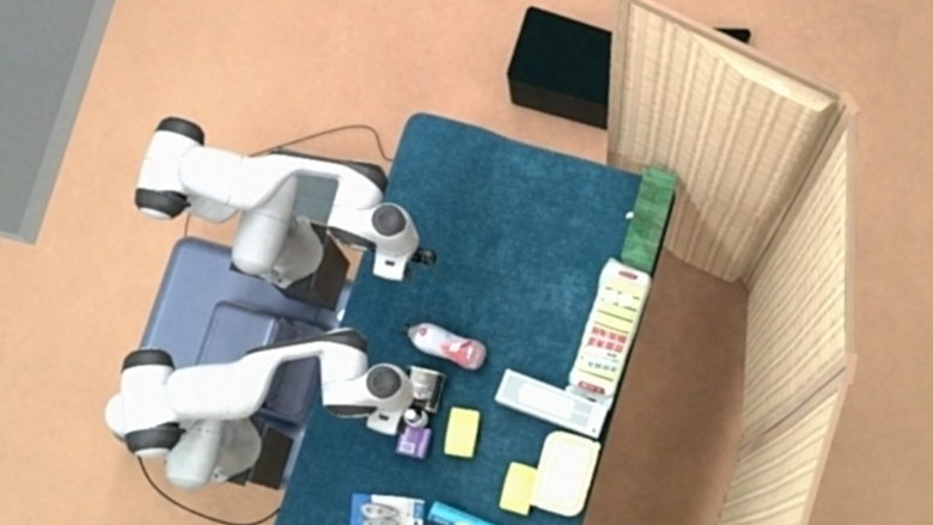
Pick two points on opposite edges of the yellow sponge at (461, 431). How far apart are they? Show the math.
Physical size: about 11.0 cm
Endpoints: (458, 455), (465, 410)
Size in the image = sqrt((465 - 458)^2 + (455 - 410)^2) = 46 px
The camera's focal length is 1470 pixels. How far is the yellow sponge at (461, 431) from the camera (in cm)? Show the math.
Depth = focal length * physical size / size in the image = 1470 * 11.0 / 46 = 351.5 cm
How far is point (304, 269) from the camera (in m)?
3.619
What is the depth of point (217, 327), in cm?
362.0
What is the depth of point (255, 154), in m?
4.504
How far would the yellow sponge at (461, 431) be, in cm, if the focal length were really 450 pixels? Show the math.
Depth = focal length * physical size / size in the image = 450 * 11.0 / 46 = 107.6 cm
